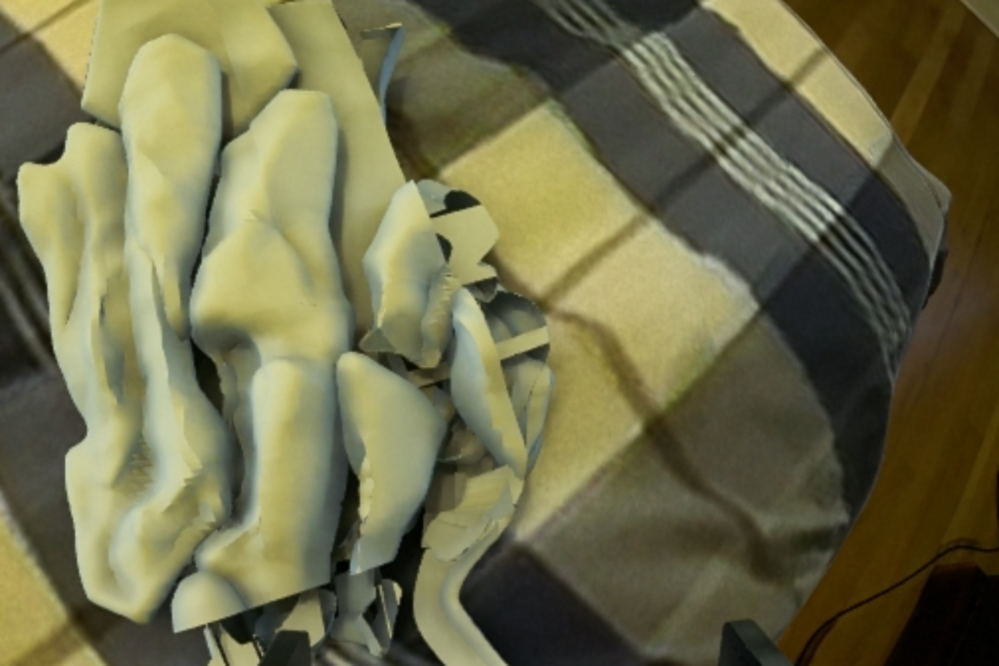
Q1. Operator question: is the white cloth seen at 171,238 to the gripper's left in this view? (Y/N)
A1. Y.

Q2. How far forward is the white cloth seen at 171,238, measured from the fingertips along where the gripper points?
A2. 2.8 inches.

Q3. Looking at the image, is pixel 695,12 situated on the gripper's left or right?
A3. Right.

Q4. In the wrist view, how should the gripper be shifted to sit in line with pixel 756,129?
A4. Right 6.3 inches, up 6.9 inches.

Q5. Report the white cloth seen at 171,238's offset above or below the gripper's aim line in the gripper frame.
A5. Up 3.8 inches.

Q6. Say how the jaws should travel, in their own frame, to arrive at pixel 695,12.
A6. Right 5.2 inches, up 10.1 inches, forward 10.4 inches.

